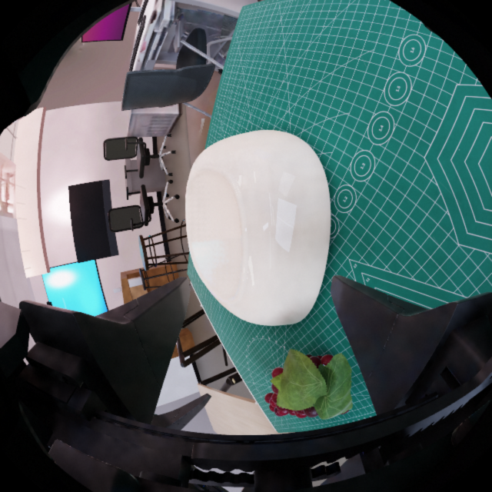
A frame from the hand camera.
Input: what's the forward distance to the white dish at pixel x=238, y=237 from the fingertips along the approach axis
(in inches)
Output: 3.4 in.
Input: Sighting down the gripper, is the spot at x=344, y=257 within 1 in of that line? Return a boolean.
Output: False
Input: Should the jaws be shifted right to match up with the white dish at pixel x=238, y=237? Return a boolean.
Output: False
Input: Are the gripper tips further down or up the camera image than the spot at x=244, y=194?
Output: Down.
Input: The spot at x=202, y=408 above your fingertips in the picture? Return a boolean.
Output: False.
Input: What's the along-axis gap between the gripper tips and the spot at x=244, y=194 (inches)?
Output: 3.2 in.
